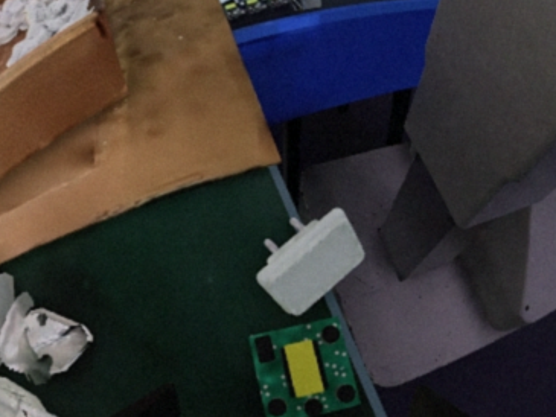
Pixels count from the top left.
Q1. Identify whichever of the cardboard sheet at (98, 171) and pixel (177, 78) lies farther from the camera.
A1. pixel (177, 78)

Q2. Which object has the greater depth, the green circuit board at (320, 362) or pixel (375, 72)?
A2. pixel (375, 72)

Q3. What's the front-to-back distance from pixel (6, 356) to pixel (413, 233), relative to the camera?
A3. around 16.0 inches

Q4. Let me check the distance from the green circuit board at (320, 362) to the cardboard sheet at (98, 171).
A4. around 7.3 inches

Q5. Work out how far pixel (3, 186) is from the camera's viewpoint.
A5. around 9.0 inches

